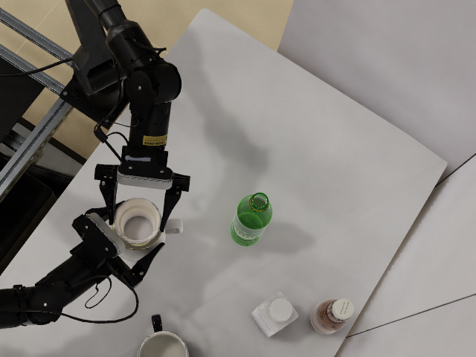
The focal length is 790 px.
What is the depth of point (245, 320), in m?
1.465
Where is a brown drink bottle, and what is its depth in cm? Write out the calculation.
Pixel: (332, 314)
Edge pixels: (325, 299), (339, 329)
Apparent span = sqrt((339 - 325)^2 + (329 - 299)^2) = 33 px
Physical span ≈ 5.7 cm
Distance from the camera = focal length * physical span / apparent span = 790 * 5.7 / 33 = 136.5 cm
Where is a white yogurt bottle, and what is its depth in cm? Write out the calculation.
Pixel: (279, 315)
Edge pixels: (265, 301), (283, 327)
Apparent span = sqrt((283 - 265)^2 + (327 - 301)^2) = 32 px
Physical span ≈ 5.4 cm
Distance from the camera = focal length * physical span / apparent span = 790 * 5.4 / 32 = 133.3 cm
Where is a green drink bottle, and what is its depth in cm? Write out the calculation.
Pixel: (245, 231)
Edge pixels: (235, 211), (266, 226)
Apparent span = sqrt((266 - 235)^2 + (226 - 211)^2) = 34 px
Physical span ≈ 5.8 cm
Distance from the camera = focal length * physical span / apparent span = 790 * 5.8 / 34 = 134.8 cm
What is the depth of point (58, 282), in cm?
117.5
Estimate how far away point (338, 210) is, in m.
1.541
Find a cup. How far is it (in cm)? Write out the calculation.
Pixel: (137, 213)
Edge pixels: (137, 197), (137, 243)
Apparent span = 243 - 197 = 46 px
Physical span ≈ 7.3 cm
Distance from the camera = focal length * physical span / apparent span = 790 * 7.3 / 46 = 125.4 cm
